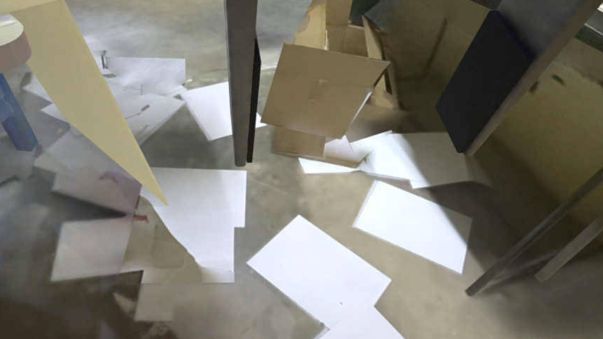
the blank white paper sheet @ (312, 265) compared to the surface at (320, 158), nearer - The blank white paper sheet @ (312, 265).
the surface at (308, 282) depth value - 4.0 feet.
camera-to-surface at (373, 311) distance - 3.9 feet.
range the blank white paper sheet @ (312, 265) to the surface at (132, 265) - 1.7 feet.
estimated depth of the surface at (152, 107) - 5.6 feet.
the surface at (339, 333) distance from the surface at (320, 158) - 2.2 feet.
